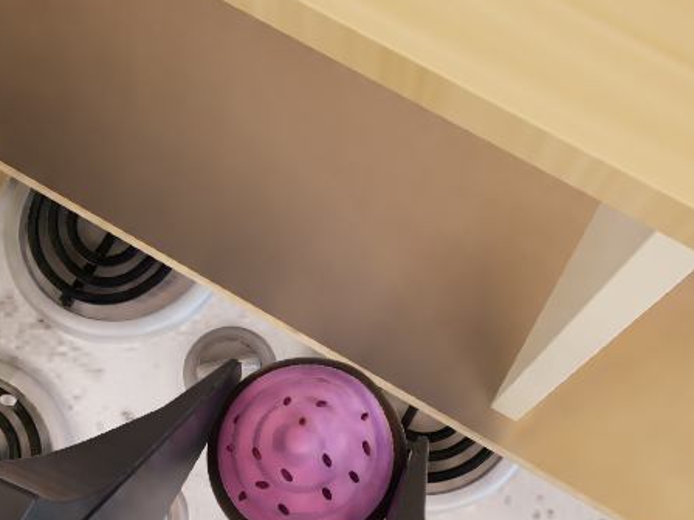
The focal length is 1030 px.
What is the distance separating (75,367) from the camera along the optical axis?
1.929 ft

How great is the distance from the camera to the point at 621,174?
5.70 inches

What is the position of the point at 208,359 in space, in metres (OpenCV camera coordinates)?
(-0.079, 0.057, 0.580)

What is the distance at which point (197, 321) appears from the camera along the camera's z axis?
23.56 inches

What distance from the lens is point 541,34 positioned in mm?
150

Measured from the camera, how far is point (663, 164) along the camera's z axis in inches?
5.69

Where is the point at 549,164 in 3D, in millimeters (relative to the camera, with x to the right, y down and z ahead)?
(30, -14, 154)

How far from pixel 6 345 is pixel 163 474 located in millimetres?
385

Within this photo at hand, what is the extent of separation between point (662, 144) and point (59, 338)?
1.635 feet

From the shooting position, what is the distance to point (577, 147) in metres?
0.14

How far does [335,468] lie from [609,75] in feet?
0.42

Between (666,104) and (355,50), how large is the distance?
0.150ft

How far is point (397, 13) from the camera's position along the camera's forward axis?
15.1cm

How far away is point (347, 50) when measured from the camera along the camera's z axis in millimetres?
156

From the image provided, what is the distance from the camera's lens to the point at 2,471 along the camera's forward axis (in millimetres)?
181

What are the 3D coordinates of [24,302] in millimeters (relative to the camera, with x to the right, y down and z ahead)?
(-189, 25, 599)

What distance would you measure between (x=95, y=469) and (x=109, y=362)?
395mm

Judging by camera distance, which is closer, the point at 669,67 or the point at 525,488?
the point at 669,67

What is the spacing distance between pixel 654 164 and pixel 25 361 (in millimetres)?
504
